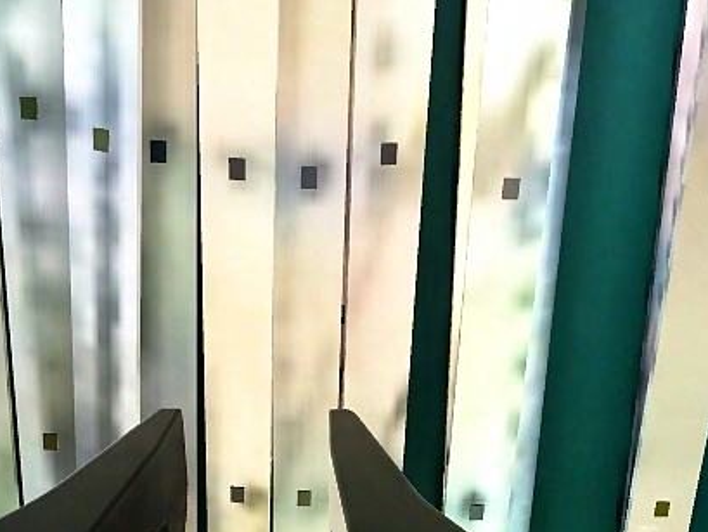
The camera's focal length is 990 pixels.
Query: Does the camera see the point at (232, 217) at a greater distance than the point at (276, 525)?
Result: No.
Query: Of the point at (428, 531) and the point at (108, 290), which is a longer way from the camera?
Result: The more distant is the point at (108, 290).
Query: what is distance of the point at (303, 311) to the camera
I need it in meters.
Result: It's about 0.130 m away.
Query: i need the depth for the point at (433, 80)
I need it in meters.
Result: About 0.121 m.
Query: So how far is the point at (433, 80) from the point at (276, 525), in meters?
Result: Somewhere around 0.069 m.
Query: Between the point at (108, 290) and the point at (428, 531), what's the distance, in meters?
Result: That's roughly 0.061 m.
